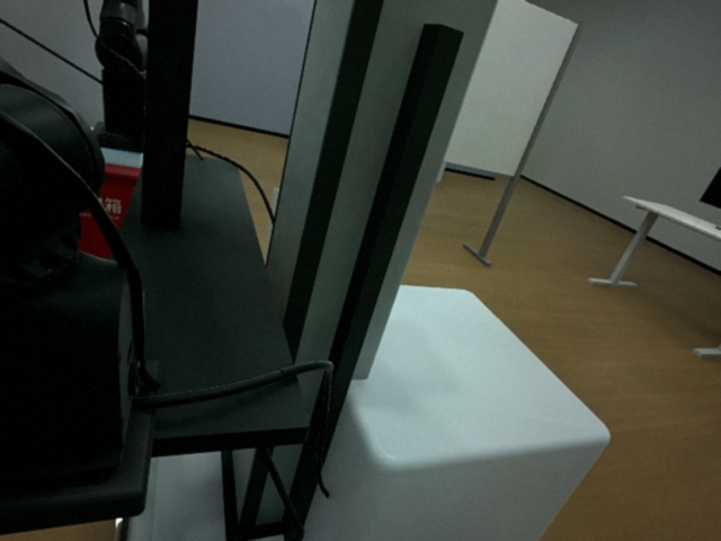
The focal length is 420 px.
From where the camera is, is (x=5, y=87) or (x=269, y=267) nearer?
(x=5, y=87)

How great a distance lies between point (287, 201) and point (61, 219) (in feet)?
1.200

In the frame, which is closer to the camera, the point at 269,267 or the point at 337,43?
the point at 337,43

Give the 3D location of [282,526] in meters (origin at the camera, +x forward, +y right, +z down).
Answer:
(0.712, -0.132, 0.432)

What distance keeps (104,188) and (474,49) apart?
1.482 m

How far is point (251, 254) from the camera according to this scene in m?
0.470

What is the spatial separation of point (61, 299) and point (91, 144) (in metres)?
0.070

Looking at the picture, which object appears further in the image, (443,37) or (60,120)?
(443,37)

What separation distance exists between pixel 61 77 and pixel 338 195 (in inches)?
65.34

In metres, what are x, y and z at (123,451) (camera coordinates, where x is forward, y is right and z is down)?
(0.214, -0.120, 0.092)

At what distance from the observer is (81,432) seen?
0.194m

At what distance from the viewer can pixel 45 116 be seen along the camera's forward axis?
17.0cm

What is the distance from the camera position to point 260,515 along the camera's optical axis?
692 mm

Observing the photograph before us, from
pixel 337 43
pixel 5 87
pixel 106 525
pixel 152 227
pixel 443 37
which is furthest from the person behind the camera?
pixel 106 525

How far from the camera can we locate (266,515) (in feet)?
2.288

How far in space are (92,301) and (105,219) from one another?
3.5cm

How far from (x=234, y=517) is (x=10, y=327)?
2.217ft

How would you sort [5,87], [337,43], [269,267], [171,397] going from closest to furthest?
1. [5,87]
2. [171,397]
3. [337,43]
4. [269,267]

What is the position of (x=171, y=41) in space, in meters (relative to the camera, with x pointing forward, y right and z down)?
(0.389, -0.174, -0.211)

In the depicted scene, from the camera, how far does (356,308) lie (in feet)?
1.626

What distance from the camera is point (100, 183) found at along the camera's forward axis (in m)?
0.197

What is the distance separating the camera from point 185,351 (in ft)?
1.009

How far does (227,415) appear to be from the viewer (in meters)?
0.266
